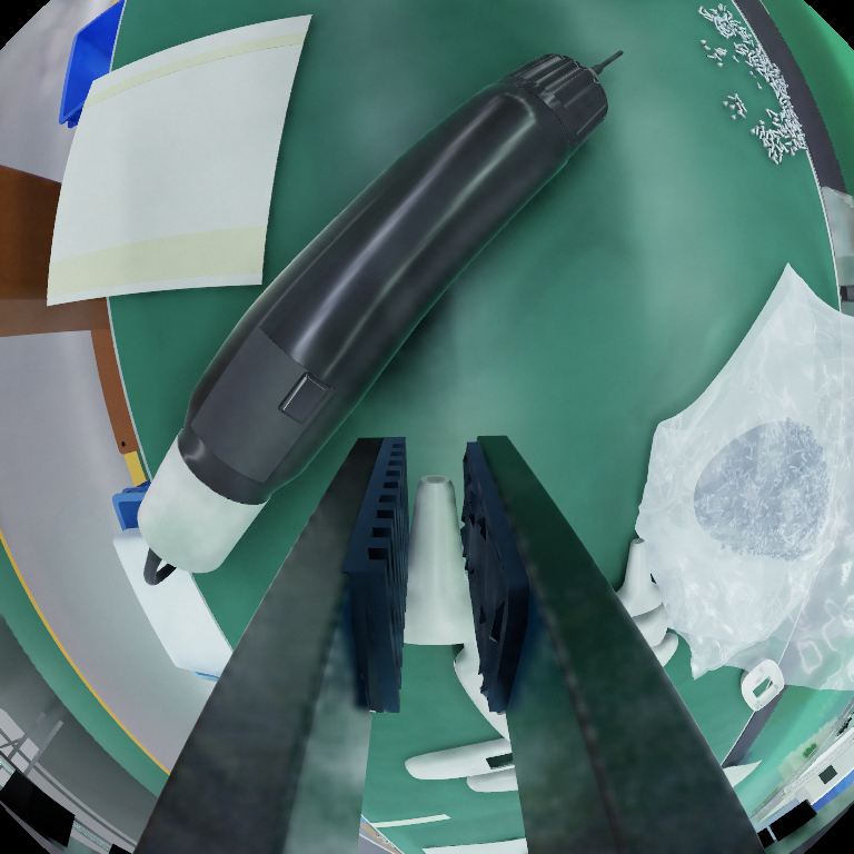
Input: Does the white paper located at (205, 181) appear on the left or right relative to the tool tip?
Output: left
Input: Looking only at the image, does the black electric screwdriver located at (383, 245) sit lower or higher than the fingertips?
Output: higher
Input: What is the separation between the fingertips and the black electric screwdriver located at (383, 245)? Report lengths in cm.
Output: 5.7
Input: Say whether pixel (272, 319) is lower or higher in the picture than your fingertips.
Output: higher
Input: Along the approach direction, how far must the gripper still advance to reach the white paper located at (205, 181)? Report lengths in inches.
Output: 2.5
